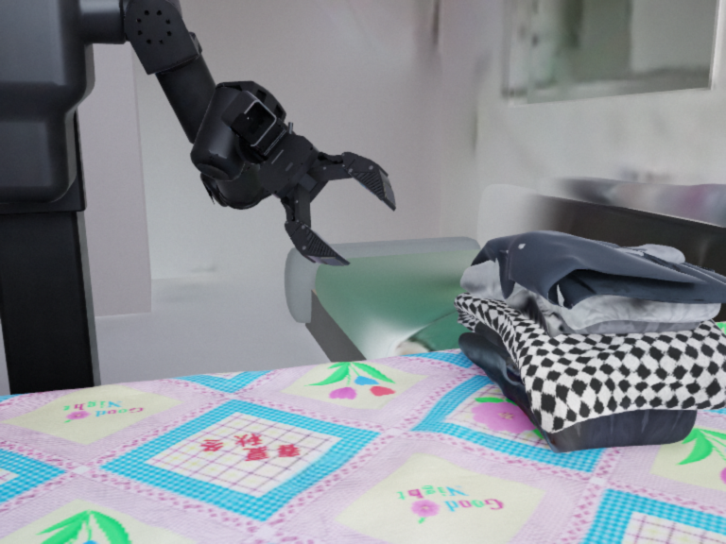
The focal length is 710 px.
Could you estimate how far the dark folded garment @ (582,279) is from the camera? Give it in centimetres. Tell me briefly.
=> Looking through the camera, the dark folded garment @ (582,279) is about 73.3 cm away.
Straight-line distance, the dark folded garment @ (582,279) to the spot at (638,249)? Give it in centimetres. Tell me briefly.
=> The estimated distance from the spot at (638,249) to the dark folded garment @ (582,279) is 12.4 cm.
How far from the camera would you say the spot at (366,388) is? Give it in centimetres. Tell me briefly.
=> From the viewpoint of this photo, the spot at (366,388) is 98.5 cm away.
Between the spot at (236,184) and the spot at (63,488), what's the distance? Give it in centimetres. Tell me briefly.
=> A string stretched from the spot at (236,184) to the spot at (63,488) would measure 52.4 cm.
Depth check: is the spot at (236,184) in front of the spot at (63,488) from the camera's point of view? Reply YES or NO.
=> NO
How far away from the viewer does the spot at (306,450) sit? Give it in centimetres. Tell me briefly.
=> Relative to the camera, the spot at (306,450) sits at a depth of 80.9 cm.
